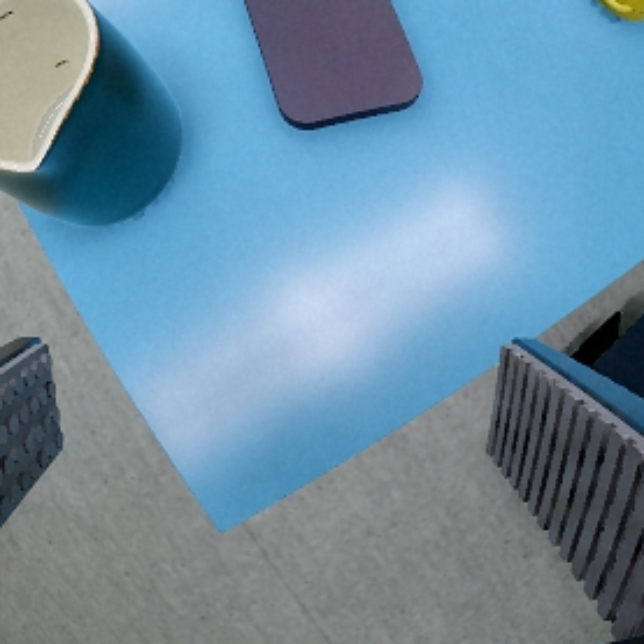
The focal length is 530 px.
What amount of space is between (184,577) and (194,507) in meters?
0.188

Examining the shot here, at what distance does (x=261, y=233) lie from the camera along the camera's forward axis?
0.927 ft

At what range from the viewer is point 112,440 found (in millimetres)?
1129

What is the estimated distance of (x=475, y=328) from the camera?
283 millimetres

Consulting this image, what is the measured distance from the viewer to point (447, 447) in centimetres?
113.4

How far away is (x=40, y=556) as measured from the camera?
1.122m

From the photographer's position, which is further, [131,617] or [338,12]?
[131,617]

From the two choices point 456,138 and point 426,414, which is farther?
point 426,414

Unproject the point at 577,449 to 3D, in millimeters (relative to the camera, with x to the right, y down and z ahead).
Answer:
(35, 16, 64)

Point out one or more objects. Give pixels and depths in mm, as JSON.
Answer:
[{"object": "purple phone", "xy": [312, 38], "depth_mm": 272}, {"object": "dark teal mug", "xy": [52, 105], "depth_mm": 275}]

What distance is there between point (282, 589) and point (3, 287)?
100.5 cm

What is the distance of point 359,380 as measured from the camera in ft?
0.924

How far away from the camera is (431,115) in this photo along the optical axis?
284 mm

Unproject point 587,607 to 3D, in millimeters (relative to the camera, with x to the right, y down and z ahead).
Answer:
(721, 727, 1130)

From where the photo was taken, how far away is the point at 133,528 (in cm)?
112.6

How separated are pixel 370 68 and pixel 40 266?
1.108 m

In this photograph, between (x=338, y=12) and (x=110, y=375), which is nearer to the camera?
(x=338, y=12)

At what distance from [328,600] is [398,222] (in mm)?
1103
